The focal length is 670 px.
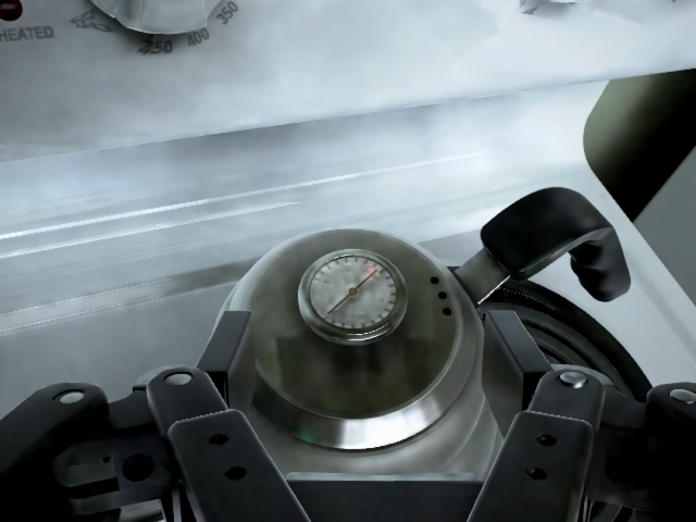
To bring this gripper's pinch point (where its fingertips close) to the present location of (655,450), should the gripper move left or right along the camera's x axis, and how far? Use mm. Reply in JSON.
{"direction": "right", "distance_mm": 49}

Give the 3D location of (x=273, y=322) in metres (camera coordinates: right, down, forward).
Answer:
(-0.024, 0.020, 0.215)

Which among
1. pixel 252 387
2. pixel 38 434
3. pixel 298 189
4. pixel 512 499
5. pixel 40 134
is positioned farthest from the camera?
pixel 298 189

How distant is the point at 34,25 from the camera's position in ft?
0.674

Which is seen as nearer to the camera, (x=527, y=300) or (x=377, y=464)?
(x=377, y=464)

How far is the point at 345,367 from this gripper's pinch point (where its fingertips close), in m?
0.032

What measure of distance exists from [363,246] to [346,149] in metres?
0.156

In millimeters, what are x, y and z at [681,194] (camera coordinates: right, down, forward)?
(323, -65, 654)

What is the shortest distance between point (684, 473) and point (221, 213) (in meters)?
0.284

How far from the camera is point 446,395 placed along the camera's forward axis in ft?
0.679

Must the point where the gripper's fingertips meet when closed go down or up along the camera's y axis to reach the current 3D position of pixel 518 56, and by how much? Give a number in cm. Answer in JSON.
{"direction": "up", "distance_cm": 10.9}

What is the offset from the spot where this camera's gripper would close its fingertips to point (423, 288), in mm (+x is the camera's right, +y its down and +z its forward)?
(20, -12, 46)

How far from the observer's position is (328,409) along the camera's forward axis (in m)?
0.199

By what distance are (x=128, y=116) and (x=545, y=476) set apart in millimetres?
192

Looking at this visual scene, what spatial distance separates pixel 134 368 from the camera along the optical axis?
317 millimetres

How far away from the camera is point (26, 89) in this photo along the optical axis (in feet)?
0.705

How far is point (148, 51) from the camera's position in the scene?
8.82 inches

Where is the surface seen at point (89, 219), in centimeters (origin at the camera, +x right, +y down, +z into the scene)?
(-12.9, -2.1, 33.8)

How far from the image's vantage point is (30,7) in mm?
202

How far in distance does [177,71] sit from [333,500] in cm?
17.7

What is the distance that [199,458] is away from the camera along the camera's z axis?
9.4 centimetres

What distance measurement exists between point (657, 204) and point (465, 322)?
1.783ft

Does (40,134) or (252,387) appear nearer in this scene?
(252,387)

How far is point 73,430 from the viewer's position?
4.47 inches

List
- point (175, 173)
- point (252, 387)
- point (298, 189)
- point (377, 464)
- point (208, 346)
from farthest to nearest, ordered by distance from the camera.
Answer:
point (298, 189) > point (175, 173) > point (377, 464) > point (252, 387) > point (208, 346)

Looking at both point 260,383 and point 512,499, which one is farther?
point 260,383

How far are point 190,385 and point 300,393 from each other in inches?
3.23
